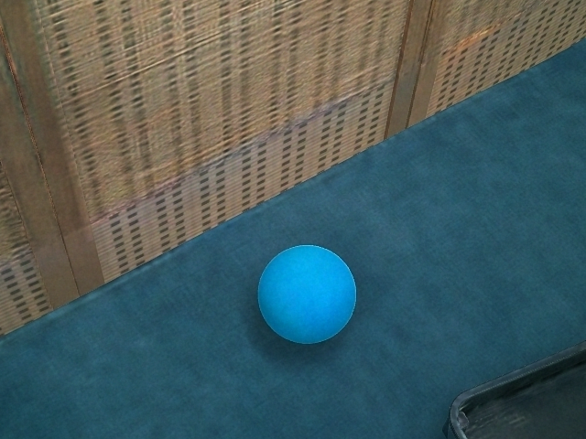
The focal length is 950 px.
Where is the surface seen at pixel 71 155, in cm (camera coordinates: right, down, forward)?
(-22.4, -6.4, 95.9)

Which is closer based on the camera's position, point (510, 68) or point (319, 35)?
point (319, 35)

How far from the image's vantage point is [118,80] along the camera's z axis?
3.032 ft

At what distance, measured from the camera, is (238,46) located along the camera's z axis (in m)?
0.989

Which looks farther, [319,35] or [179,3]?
[319,35]

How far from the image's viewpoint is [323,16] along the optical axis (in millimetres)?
1034

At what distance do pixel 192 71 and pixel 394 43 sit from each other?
0.969 feet

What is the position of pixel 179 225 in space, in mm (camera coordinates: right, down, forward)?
(-142, 7, 1194)

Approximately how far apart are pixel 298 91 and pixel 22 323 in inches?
17.33

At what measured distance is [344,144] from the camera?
1.277m

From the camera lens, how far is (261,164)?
119.4 centimetres

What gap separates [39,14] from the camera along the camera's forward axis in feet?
2.639

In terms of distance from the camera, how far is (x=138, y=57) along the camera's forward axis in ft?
3.001

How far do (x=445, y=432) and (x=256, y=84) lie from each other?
21.80 inches

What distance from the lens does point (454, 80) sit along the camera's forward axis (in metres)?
1.335

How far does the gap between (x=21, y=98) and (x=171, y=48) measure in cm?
15.8

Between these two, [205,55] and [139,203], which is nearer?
[205,55]
